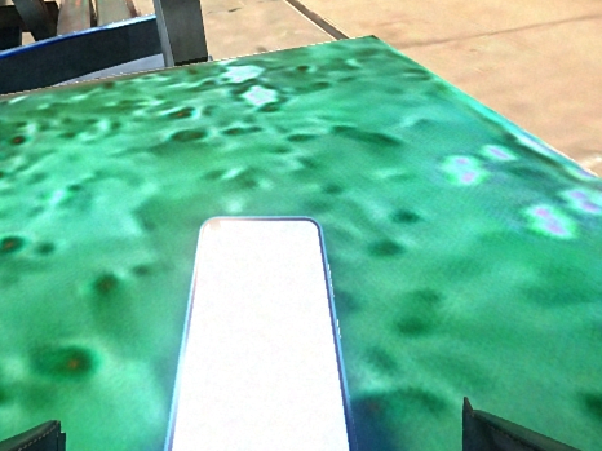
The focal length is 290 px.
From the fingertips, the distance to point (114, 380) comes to 0.106 m.
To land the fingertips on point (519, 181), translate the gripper 0.195 m to the right, 0.066 m up and 0.161 m forward.
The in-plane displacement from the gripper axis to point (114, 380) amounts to 0.072 m to the left and 0.031 m down.
